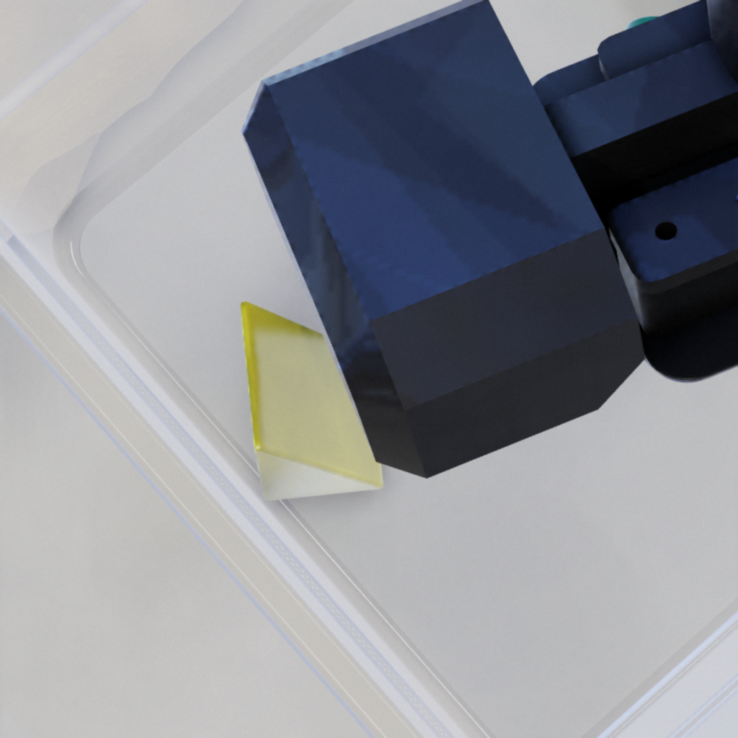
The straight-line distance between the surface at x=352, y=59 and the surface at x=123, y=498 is 21.5 cm.
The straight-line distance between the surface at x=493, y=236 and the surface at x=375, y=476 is 21.4 cm.
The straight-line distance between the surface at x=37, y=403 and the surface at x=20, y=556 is 3.3 cm.
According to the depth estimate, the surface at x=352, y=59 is 37.7 cm from the camera.
